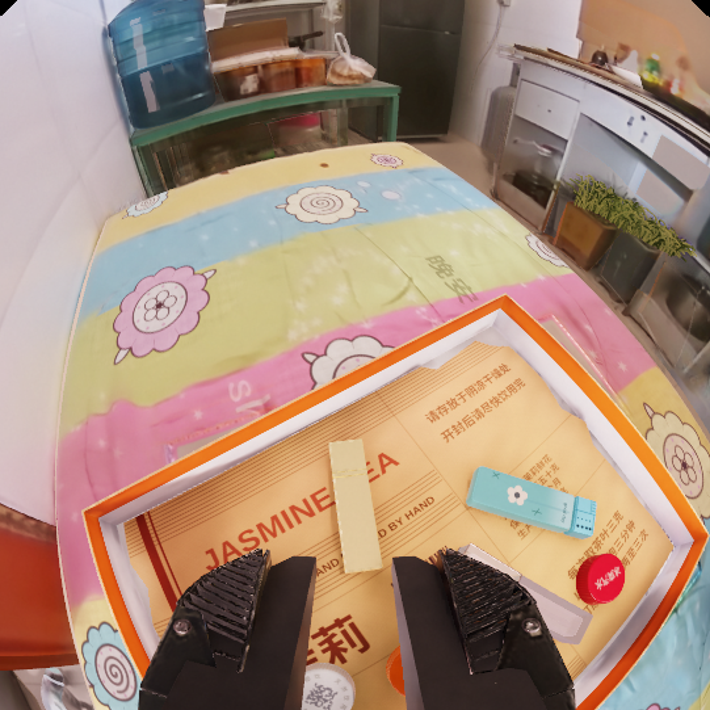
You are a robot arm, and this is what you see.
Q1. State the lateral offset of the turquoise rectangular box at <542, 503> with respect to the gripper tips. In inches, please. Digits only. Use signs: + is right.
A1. 4.1

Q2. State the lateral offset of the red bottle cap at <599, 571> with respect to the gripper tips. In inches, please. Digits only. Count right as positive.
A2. 5.3

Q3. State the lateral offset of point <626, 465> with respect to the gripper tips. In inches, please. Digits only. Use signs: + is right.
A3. 7.3

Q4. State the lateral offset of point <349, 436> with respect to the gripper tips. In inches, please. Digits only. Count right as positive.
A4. -0.1

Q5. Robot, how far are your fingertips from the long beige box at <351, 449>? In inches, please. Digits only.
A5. 2.5

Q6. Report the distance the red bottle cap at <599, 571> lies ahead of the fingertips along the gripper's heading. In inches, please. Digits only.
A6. 0.4

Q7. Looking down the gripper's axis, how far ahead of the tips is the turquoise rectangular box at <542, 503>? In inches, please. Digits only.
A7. 1.6

